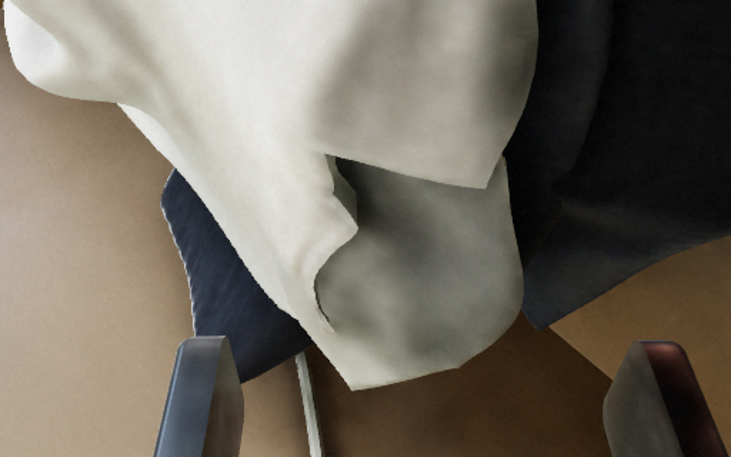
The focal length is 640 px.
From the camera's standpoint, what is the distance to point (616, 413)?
10.1cm

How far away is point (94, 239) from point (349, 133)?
0.195m

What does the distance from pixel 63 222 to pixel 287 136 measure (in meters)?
0.190

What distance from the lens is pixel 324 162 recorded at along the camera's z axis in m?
0.130

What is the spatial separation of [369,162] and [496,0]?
0.136 feet

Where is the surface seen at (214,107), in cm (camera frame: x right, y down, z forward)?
(-3.8, -3.0, 16.0)

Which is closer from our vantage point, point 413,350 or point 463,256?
point 463,256

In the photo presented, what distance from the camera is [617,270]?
17.4cm

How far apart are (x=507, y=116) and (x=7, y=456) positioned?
22.4 centimetres

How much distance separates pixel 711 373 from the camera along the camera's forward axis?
0.741 feet

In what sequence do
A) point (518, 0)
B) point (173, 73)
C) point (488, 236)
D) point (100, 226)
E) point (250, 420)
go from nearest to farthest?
point (518, 0)
point (488, 236)
point (173, 73)
point (250, 420)
point (100, 226)

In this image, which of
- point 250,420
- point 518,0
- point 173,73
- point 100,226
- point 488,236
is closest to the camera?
point 518,0

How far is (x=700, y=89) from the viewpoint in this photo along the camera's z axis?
0.113 meters

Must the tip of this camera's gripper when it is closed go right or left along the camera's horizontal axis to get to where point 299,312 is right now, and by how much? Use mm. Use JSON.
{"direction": "left", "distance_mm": 28}

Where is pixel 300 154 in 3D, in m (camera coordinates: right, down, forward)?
(-0.013, -0.015, 0.128)

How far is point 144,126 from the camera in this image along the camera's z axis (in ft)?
0.822

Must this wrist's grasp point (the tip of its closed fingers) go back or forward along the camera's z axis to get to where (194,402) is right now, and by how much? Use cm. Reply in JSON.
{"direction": "back", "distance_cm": 1.9}

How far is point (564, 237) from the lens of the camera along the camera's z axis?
0.582ft

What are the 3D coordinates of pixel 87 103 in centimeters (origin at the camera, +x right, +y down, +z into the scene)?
(-13.5, -6.1, 31.1)

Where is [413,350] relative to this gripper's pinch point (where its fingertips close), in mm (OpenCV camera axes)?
(4, 14, 71)

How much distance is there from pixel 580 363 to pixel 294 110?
0.848 feet

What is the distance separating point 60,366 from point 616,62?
22.5 centimetres

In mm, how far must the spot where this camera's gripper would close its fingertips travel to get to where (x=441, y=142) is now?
34

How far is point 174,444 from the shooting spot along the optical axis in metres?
0.080

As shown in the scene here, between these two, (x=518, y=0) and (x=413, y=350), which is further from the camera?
(x=413, y=350)

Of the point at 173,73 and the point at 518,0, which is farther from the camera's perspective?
the point at 173,73

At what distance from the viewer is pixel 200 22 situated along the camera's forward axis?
0.440 ft
